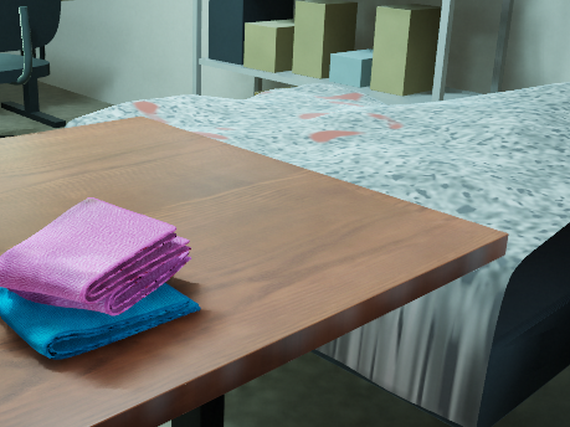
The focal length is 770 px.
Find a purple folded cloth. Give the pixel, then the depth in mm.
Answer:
(73, 247), 691 mm

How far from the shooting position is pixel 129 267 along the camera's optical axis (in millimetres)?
688

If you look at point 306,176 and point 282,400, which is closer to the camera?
point 306,176

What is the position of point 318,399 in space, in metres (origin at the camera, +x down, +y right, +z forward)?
(0.462, 0.083, 1.919)

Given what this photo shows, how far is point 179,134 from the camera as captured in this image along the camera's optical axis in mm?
1380

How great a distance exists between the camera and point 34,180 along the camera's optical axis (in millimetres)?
1099

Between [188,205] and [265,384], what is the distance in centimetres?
104.3

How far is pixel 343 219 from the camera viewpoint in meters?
1.008

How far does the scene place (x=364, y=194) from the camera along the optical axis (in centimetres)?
110.9

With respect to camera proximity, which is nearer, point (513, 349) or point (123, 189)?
point (123, 189)

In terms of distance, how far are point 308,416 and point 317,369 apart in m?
0.215

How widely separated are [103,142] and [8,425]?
803 millimetres

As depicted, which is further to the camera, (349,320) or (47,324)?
(349,320)

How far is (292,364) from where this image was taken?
2.066 metres

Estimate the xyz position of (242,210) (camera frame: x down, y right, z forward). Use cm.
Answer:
(-0.4, -5.6, 102.2)

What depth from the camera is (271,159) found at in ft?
4.119

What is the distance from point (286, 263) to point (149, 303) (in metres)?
0.190

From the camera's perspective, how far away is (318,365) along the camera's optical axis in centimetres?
206.7
